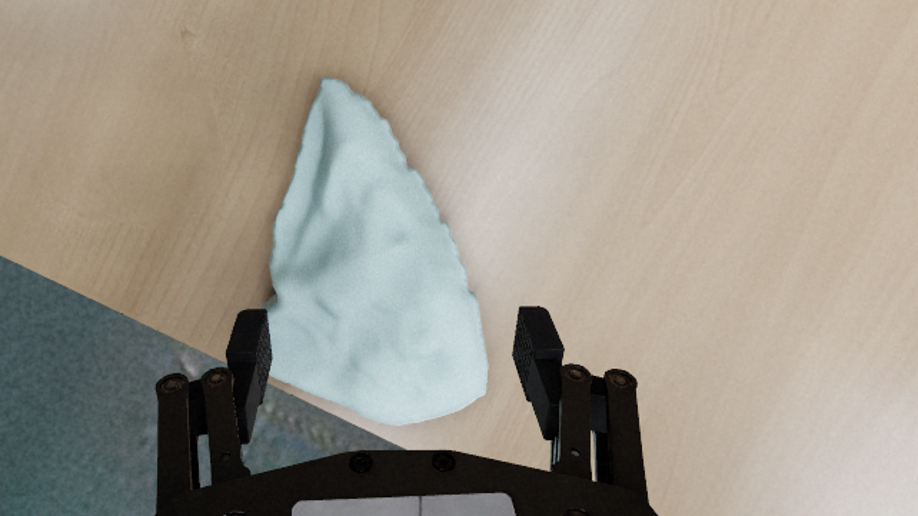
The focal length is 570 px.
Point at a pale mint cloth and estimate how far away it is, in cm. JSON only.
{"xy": [378, 269], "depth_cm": 24.1}
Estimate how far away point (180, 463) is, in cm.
11.5
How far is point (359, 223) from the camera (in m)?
0.24
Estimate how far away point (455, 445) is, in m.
0.28
